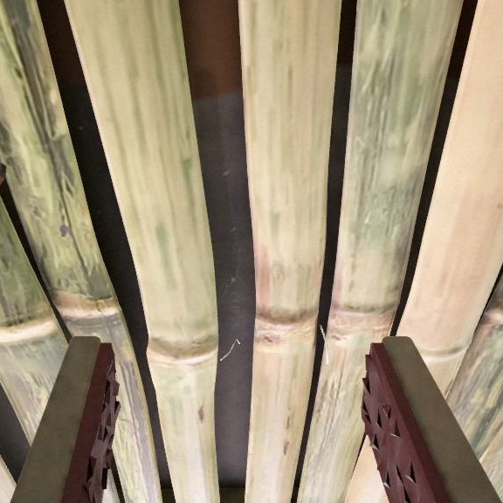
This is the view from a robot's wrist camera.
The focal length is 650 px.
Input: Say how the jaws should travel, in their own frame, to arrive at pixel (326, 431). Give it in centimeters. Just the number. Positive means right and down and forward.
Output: [5.4, 15.1, 15.2]
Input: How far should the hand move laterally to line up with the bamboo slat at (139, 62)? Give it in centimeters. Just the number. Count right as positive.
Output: -2.3
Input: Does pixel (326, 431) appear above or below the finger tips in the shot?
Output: Below.
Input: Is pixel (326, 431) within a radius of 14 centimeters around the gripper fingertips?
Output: Nope.
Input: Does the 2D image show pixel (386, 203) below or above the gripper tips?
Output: Above.
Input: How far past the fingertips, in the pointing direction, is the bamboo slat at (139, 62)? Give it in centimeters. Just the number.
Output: 7.3
